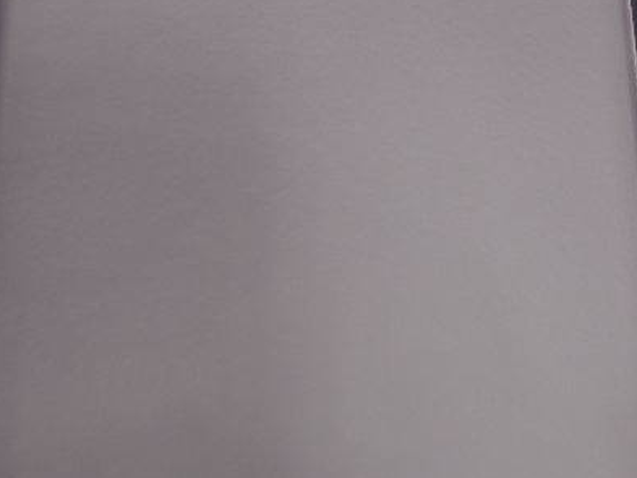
Operator: Give an estimate of the distance between the point at (594, 261) and the point at (85, 255). [meters]
Robot: 0.053 metres
Operator: depth of the point at (427, 344)
[meters]
Robot: 0.156 metres
Operator: Can you estimate how far the point at (41, 145) is from the point at (7, 415)? [meters]
Robot: 0.026 metres
Operator: How far back from the lens is the point at (203, 240)? [meters]
Robot: 0.152 metres
Operator: I'd like the distance from the camera to the point at (594, 261). [meters]
Robot: 0.167 metres
Operator: How far is the point at (203, 240) to the point at (427, 344)? [meters]
Robot: 0.024 metres
